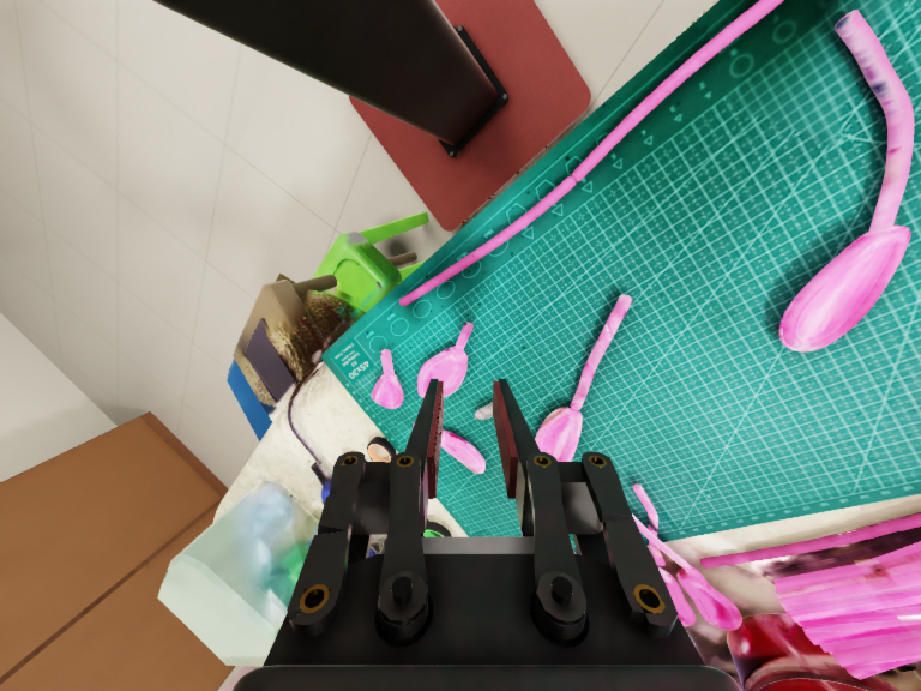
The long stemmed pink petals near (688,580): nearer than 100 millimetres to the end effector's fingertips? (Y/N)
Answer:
N
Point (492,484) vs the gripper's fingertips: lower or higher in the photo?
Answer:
lower
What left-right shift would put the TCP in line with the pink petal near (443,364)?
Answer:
19 millimetres left
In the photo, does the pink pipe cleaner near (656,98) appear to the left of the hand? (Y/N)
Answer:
N
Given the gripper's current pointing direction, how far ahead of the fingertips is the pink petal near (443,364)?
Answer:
72 millimetres
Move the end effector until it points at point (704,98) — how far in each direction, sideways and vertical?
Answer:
117 millimetres right, then 156 millimetres up
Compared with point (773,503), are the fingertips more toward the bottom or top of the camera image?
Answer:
top
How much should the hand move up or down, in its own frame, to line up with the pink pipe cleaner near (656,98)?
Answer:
156 millimetres up
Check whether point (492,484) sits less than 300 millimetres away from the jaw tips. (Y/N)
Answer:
Y
